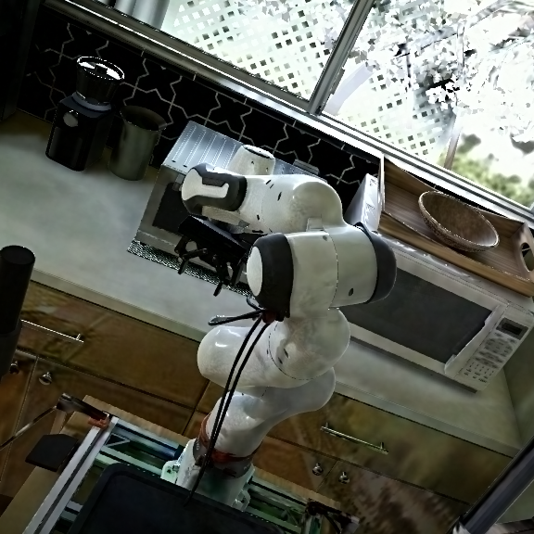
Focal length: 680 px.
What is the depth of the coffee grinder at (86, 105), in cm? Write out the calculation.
Real size ~ 30.9 cm
Edges: (68, 167), (101, 59)
Size in the image = sqrt((101 - 68)**2 + (167 - 59)**2) = 113 px
Depth = focal length * real size / size in the image = 680 * 30.9 / 113 = 185.9 cm
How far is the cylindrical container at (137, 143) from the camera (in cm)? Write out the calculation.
Real size ~ 21.3 cm
Edges: (129, 180), (145, 108)
Size in the image = sqrt((145 - 129)**2 + (180 - 108)**2) = 74 px
Depth = focal length * real size / size in the image = 680 * 21.3 / 74 = 195.7 cm
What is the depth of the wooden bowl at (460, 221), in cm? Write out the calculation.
Real size ~ 23.8 cm
Edges: (419, 198), (493, 248)
Size in the image = sqrt((493 - 419)**2 + (248 - 198)**2) = 89 px
Depth = focal length * real size / size in the image = 680 * 23.8 / 89 = 181.8 cm
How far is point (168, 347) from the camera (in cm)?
162.6
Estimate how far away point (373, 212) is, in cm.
179.9
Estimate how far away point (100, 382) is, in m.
1.689
